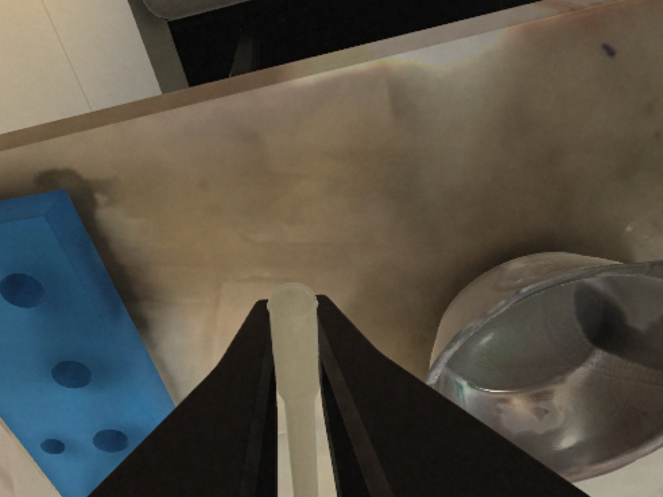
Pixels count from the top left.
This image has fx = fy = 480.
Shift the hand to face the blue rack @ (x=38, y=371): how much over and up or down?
Left by 0.075 m, down by 0.034 m.
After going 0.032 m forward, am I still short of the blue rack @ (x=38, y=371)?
Nope.
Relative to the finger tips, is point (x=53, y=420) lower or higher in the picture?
Lower.
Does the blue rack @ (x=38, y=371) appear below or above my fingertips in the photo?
Below.
